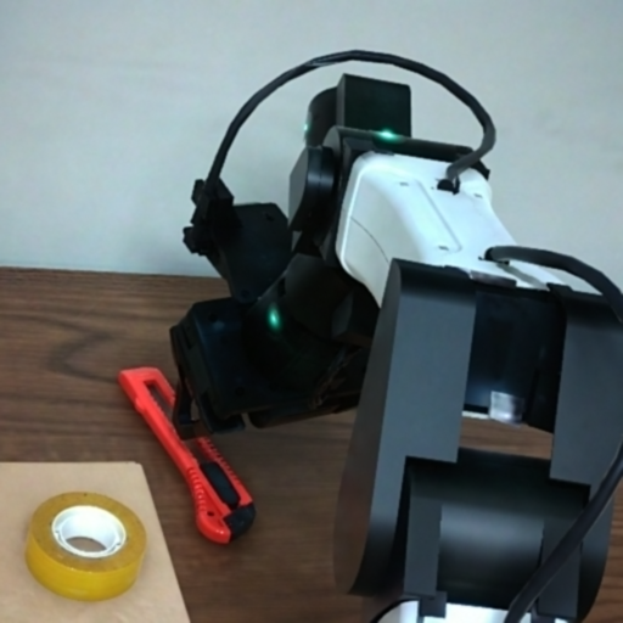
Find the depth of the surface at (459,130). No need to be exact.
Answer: The surface at (459,130) has a depth from the camera of 1.3m.
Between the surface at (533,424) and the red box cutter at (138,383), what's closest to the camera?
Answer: Checking the surface at (533,424) against the red box cutter at (138,383), the one with less depth is the surface at (533,424).
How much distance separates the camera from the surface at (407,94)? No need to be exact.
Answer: Along the camera's viewing axis, the surface at (407,94) is 1.1m out.
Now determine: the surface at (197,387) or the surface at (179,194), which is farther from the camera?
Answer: Between the surface at (197,387) and the surface at (179,194), the one lying at greater depth is the surface at (179,194).
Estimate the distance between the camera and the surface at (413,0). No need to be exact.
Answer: The range from the camera to the surface at (413,0) is 1.3m.
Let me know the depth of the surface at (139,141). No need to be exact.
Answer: Looking through the camera, the surface at (139,141) is about 1.3m away.
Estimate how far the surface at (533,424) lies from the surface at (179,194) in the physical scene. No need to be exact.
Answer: The Euclidean distance from the surface at (179,194) to the surface at (533,424) measures 0.6m.
